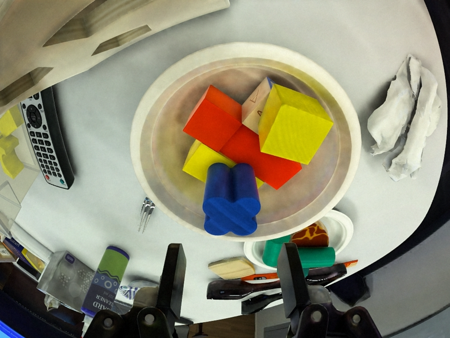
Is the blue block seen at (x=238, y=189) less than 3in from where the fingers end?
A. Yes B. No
A. Yes
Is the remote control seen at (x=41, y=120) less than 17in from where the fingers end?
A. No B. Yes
B. Yes
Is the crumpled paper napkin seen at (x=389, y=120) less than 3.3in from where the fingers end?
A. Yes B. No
B. No
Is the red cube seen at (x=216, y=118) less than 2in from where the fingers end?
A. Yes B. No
B. No
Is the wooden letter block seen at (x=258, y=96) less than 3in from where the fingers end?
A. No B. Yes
A. No
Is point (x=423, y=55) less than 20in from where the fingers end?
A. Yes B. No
A. Yes
